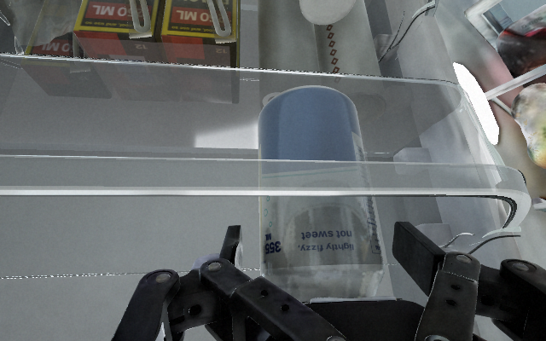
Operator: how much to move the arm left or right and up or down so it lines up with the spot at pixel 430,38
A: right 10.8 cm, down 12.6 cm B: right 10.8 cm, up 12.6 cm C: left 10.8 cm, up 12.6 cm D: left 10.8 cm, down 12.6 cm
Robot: B
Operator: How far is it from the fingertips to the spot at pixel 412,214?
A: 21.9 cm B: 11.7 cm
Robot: B
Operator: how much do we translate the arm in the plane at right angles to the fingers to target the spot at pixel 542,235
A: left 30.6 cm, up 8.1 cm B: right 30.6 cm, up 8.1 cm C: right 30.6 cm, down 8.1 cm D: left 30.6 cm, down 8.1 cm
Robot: C
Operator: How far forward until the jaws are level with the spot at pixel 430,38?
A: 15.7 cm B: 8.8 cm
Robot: B
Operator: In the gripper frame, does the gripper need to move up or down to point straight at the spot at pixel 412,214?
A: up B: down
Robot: B
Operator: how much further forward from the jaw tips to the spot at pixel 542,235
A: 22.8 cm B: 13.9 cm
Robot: B
